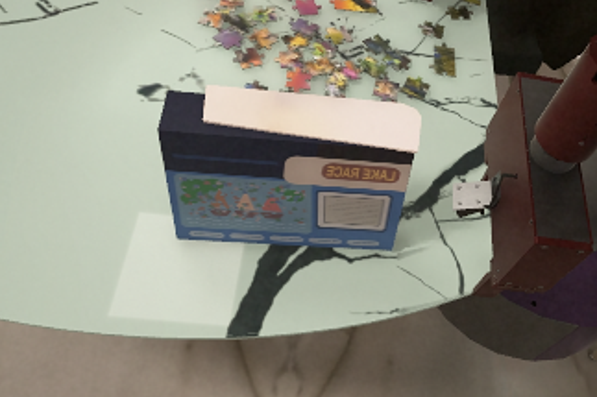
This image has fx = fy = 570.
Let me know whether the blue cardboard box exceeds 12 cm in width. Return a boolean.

True

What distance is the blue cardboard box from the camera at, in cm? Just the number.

52.8

